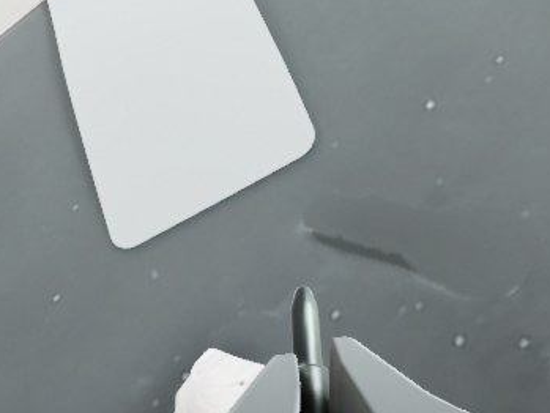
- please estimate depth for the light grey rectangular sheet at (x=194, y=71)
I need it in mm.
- Around 337 mm.
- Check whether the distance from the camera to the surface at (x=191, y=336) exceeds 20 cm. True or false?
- true
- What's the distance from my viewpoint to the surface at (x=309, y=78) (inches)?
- About 12.6 in from the camera.
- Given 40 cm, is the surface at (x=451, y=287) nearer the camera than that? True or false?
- true
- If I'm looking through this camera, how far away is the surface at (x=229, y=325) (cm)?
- It's about 27.6 cm away.
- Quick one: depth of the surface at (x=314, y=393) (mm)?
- Estimated at 134 mm.
